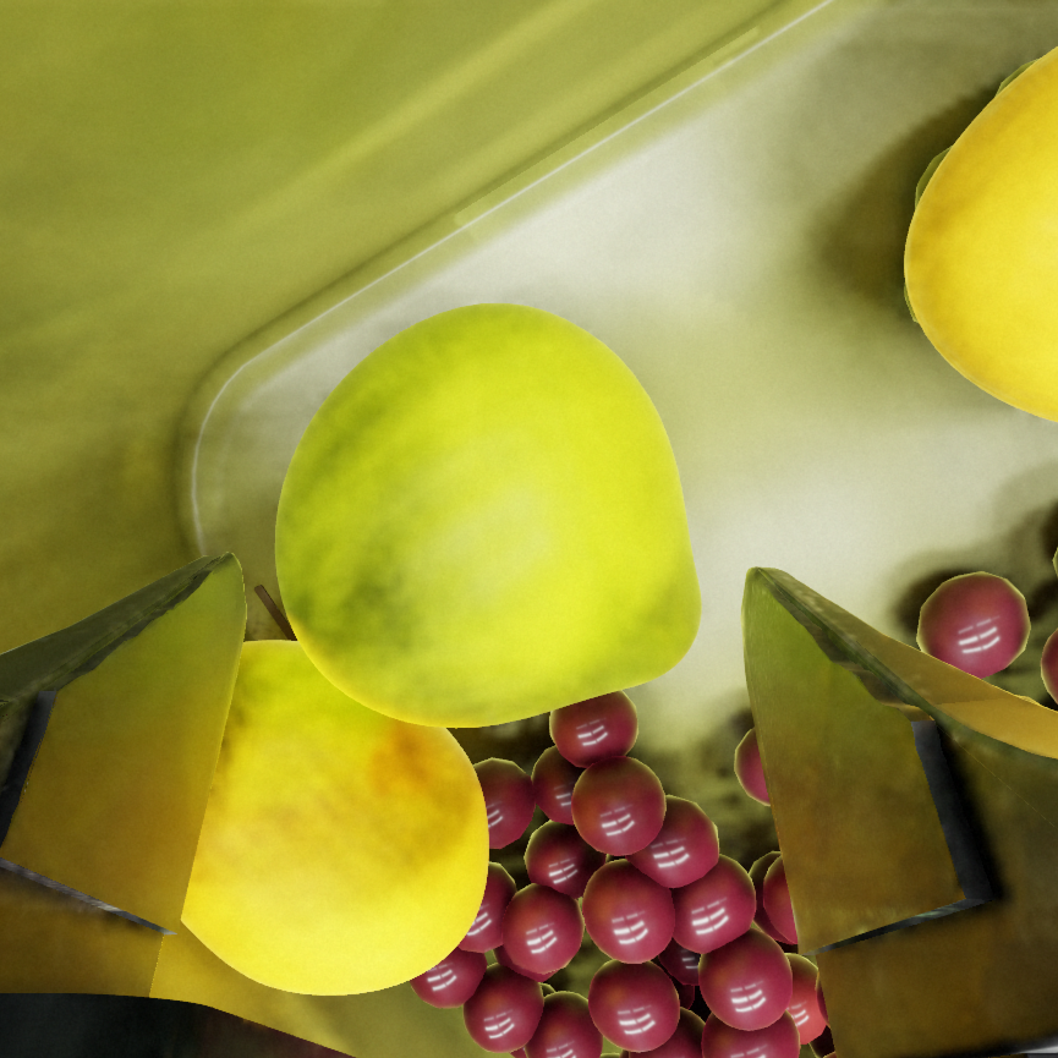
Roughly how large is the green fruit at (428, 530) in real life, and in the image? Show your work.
Actual size ≈ 6.3 cm
Edge pixels: (277, 576), (674, 458)
Size in pixels = √((674 − 277)² + (576 − 458)²) = 414 px
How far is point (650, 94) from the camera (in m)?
0.162
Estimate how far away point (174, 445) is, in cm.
20.6
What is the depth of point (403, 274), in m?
0.184
